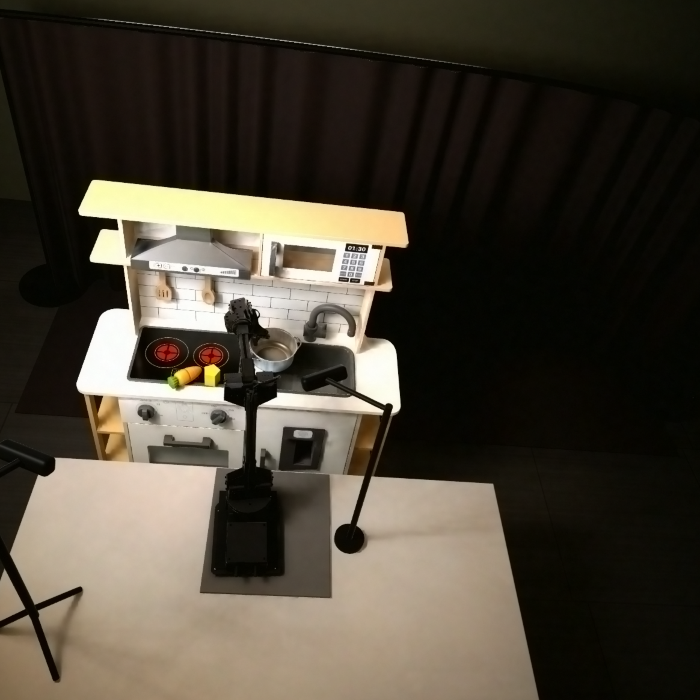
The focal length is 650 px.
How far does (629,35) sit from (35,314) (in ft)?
8.192

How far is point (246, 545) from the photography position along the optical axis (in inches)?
55.28

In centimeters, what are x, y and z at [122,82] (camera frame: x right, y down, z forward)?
(-72.1, -84.9, 202.9)

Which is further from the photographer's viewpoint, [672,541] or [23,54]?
[672,541]

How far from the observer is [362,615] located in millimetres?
1397

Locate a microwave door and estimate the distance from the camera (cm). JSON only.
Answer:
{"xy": [310, 253], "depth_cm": 149.0}

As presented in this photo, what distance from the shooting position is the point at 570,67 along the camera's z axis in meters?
2.546

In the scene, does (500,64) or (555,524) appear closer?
(555,524)

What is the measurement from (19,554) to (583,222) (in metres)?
2.043

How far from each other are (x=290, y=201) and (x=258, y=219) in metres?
0.109

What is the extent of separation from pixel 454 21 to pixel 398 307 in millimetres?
1113

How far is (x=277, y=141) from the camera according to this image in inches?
87.12

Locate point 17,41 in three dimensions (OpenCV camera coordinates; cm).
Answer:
(-98.8, -91.6, 189.9)

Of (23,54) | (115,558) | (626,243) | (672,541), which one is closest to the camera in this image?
(115,558)

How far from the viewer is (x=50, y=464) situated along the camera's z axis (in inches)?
37.04

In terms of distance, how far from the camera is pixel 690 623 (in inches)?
77.36

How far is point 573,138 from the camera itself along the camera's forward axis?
2.155m

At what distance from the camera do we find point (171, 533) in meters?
1.460
